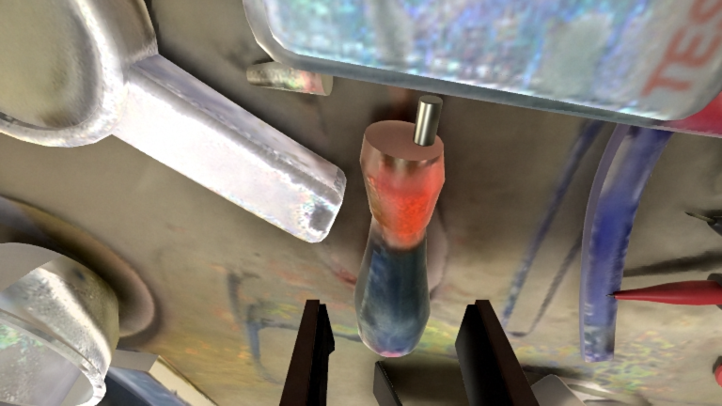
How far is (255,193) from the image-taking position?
0.358 feet

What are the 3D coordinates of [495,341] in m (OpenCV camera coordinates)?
(0.040, 0.041, 0.093)

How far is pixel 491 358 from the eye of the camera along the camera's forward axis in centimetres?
9.0

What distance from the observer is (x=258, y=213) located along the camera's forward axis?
0.377 ft

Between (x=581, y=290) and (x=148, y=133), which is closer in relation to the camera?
(x=148, y=133)

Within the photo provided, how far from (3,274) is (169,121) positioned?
118mm

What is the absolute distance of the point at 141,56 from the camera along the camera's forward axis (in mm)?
92

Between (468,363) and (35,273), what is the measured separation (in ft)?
0.621

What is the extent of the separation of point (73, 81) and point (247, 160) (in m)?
0.052

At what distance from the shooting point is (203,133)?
0.097 m

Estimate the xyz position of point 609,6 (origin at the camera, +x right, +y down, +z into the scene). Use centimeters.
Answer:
(3.4, -2.7, 4.3)

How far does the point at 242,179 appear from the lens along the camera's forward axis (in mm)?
106

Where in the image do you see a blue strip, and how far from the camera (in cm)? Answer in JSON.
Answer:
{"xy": [644, 144], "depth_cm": 9.6}

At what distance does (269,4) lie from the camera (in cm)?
4.6

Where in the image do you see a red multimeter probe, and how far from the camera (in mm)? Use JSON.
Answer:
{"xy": [702, 290], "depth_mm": 121}

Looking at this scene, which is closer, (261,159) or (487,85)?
(487,85)

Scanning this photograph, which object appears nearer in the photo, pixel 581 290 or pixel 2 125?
pixel 2 125

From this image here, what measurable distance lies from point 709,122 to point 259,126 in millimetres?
108

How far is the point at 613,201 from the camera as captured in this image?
109 millimetres
